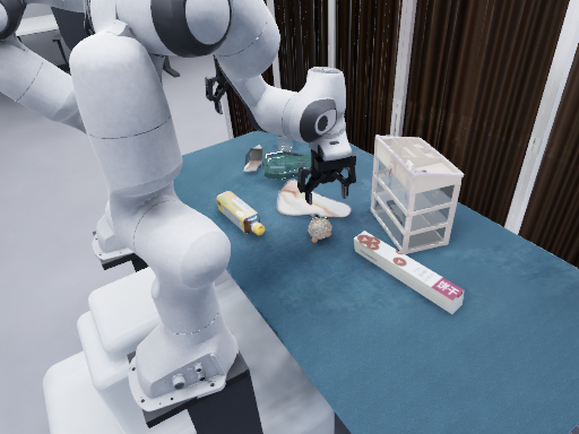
What distance is the long white box at <369, 250> from the camera at in inches? A rough figure will do. Answer in a sentence.
It's about 42 inches away.
What distance is the yellow drink bottle at <224, 200> from the camera at in inches? A rough figure will do. Answer in a sentence.
It's about 49 inches away.
What distance is the surface at <9, 309> from the camera at in inches? A rough figure will do. Answer in a sentence.
It's about 79 inches away.
What distance is the plush keychain at <319, 228> from the camera at in inches? A rough figure will do. Answer in a sentence.
It's about 45 inches away.
What distance is the surface at <209, 0> from the camera at in inches? A rough figure will do. Answer in a sentence.
It's about 18 inches away.
What distance is the surface at <152, 90> from the camera at in inches? A rough figure will do. Answer in a sentence.
It's about 20 inches away.
